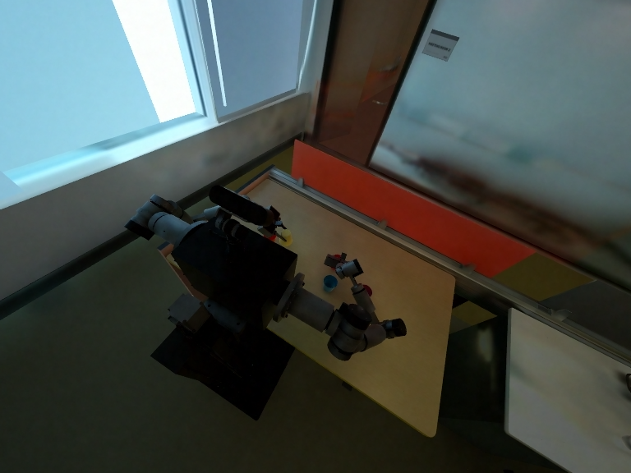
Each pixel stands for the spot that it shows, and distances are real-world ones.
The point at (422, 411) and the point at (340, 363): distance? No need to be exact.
~40 centimeters
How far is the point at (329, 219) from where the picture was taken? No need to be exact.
~155 centimeters
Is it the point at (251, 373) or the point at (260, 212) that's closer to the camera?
The point at (260, 212)
